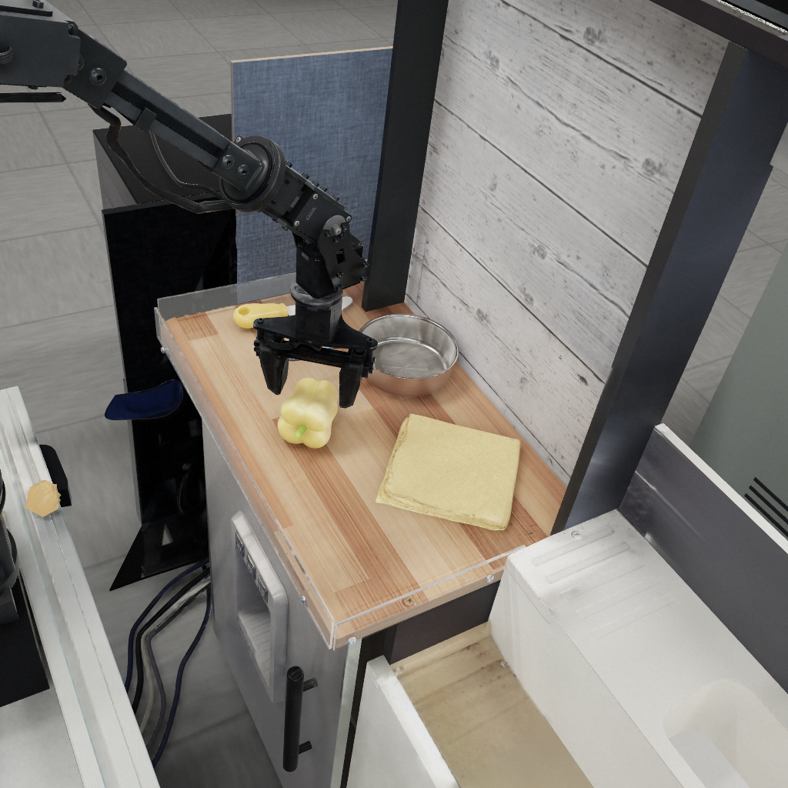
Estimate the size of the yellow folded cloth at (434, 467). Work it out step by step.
True size ≈ 10.9 cm
Edges: (390, 456), (514, 487)
Size in the image = √((514 − 390)² + (487 − 456)²) = 128 px
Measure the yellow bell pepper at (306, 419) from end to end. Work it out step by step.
True size ≈ 5.8 cm
Edges: (300, 443), (316, 380)
Size in the image = √((316 − 300)² + (443 − 380)²) = 65 px
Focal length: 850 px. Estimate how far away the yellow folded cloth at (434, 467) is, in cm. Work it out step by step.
Distance = focal length × true size ÷ size in the image = 850 × 10.9 ÷ 128 = 72.4 cm
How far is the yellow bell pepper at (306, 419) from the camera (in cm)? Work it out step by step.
Distance = focal length × true size ÷ size in the image = 850 × 5.8 ÷ 65 = 75.8 cm
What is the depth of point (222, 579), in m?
1.00
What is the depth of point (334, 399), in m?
0.73
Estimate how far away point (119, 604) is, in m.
1.19
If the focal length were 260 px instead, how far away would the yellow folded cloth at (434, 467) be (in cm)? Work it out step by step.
Distance = focal length × true size ÷ size in the image = 260 × 10.9 ÷ 128 = 22.1 cm
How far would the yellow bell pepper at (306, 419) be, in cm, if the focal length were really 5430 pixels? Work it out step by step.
Distance = focal length × true size ÷ size in the image = 5430 × 5.8 ÷ 65 = 484.5 cm
